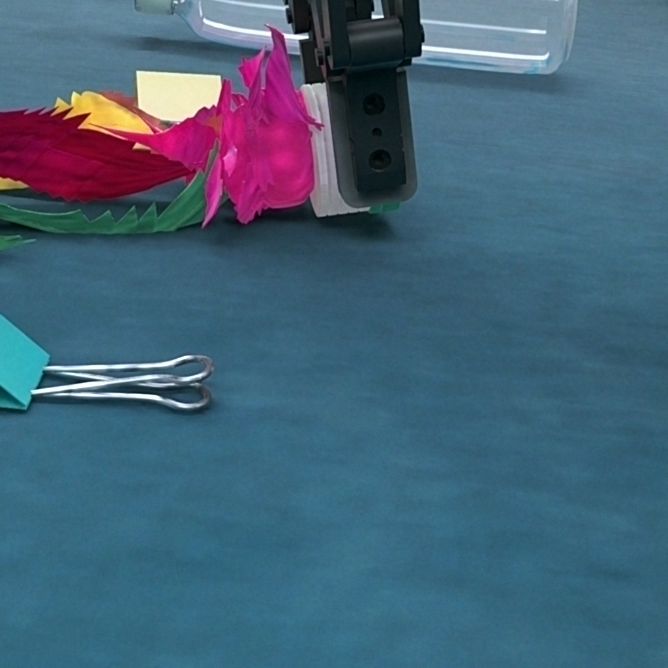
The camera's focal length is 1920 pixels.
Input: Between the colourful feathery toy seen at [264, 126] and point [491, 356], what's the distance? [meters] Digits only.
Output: 0.122
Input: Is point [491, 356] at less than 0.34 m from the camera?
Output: no
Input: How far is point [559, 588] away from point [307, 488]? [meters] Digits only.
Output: 0.059
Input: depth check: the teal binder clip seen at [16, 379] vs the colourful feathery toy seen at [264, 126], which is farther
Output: colourful feathery toy
